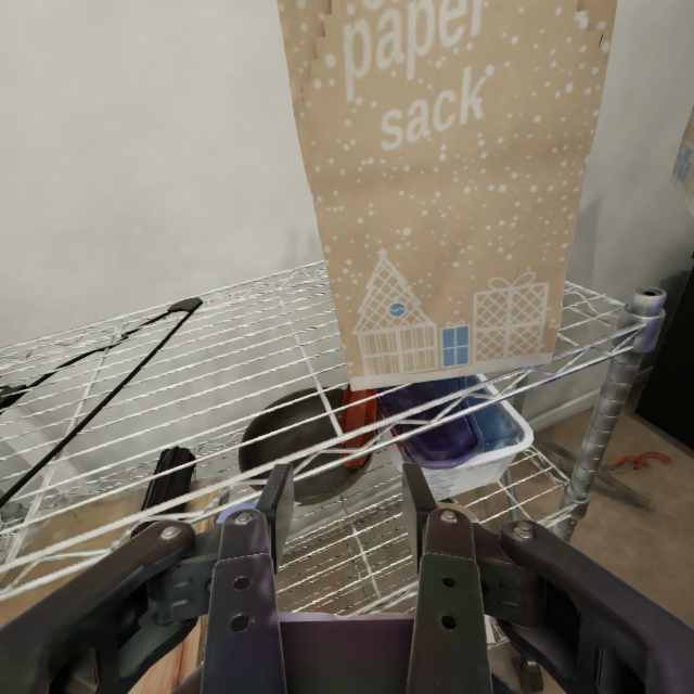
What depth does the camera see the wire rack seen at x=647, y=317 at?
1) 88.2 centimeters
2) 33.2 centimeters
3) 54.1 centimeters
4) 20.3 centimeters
2) 33.2 centimeters
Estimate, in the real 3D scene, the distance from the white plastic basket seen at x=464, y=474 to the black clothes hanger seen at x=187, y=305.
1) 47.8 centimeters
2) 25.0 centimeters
1) 47.8 centimeters
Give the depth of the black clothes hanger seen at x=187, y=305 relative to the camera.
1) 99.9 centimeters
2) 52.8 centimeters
2) 52.8 centimeters
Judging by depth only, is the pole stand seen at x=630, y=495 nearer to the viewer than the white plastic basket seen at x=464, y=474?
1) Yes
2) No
2) No
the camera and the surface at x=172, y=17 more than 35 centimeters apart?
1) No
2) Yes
2) Yes
